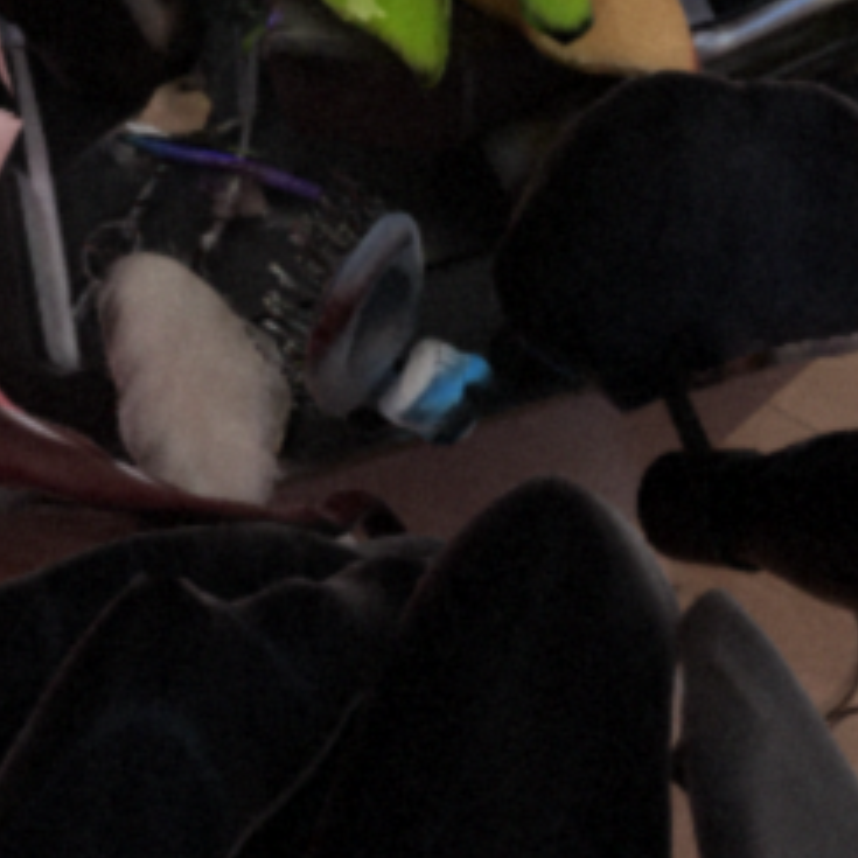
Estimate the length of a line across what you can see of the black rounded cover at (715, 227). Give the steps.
Physical size ≈ 9.0 cm
Edges: (684, 70), (745, 378)
Size in pixels = √((745 − 684)² + (378 − 70)²) = 314 px
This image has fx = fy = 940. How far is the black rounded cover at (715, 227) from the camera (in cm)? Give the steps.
Depth = focal length × physical size / size in pixels = 940 × 9.0 / 314 = 26.9 cm
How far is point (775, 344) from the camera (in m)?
0.24
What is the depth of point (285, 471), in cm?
34.4
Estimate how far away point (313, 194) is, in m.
0.40
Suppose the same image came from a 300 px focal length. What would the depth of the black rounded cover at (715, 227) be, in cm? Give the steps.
Depth = focal length × physical size / size in pixels = 300 × 9.0 / 314 = 8.6 cm
